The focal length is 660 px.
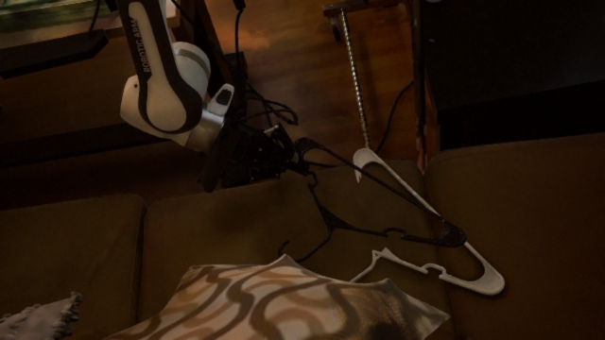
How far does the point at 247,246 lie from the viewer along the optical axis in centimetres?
123.4

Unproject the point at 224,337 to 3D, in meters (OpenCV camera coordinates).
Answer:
(-0.102, 0.220, 0.860)

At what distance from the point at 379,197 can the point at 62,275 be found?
2.043ft

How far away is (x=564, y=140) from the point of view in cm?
124.1

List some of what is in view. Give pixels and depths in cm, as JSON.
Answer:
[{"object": "black hanger", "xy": [457, 239], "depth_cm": 107.3}, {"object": "white hanger", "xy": [486, 281], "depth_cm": 109.6}, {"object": "clothing rack", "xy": [419, 109], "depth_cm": 144.3}]

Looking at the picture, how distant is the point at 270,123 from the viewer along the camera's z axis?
78.40 inches

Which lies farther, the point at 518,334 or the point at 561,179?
the point at 561,179

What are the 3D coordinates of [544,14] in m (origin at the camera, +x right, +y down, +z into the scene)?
(0.535, -0.345, 1.456)

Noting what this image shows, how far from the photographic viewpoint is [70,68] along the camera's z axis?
230.8 cm

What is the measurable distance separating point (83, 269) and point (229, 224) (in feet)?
0.95

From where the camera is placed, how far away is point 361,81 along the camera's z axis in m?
2.04

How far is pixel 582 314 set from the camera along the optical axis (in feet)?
3.43

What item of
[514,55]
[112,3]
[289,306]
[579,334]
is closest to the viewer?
[289,306]

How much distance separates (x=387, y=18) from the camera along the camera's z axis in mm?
2186

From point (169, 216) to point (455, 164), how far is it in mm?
571

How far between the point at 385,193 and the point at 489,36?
468 mm

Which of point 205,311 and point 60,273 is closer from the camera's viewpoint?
point 205,311

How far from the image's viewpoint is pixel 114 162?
2016 millimetres
